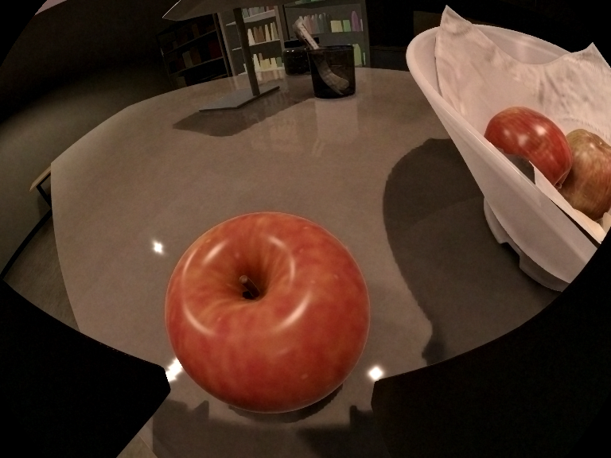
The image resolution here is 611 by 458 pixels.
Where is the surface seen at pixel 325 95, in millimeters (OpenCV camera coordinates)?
(40, -260, 414)

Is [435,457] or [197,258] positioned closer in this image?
[435,457]

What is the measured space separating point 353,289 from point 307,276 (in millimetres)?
16

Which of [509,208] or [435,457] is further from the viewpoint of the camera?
[509,208]

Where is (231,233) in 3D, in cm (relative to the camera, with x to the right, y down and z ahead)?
(-2.7, 0.2, 8.3)

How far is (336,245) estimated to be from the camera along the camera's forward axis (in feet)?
0.266

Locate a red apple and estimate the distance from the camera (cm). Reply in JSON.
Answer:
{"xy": [273, 325], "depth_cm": 5.8}

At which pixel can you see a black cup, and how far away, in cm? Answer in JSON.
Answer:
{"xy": [329, 75], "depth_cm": 37.9}

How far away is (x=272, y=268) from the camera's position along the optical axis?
0.078 meters

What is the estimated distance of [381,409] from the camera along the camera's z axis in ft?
0.179

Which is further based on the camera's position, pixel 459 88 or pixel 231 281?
pixel 459 88

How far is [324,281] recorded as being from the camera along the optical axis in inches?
2.64

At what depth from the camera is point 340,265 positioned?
7.3 centimetres

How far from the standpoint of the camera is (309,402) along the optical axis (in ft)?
0.210

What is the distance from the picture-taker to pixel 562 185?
0.112m

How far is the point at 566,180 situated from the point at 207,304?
0.254 metres

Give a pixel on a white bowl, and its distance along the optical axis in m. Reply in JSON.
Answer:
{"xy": [536, 218], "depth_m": 0.059}

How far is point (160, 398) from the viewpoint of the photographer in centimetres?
5.7

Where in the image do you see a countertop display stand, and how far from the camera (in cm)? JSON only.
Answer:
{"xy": [184, 7], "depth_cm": 22.9}

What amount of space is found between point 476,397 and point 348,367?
5.1cm

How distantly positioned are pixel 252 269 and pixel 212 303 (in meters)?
0.021
